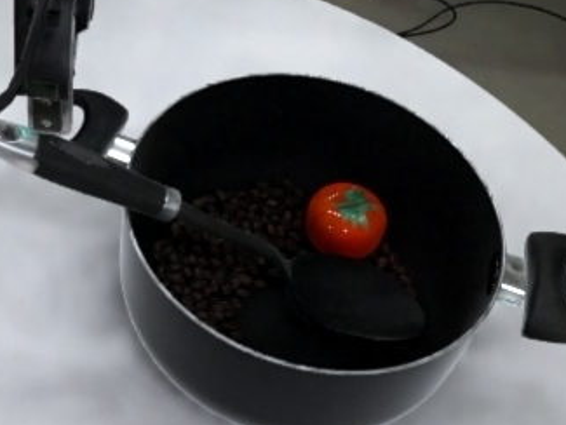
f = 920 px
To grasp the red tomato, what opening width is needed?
5.8 cm

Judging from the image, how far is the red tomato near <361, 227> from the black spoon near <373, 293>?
4.9 cm

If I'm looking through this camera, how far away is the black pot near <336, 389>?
50.7 cm

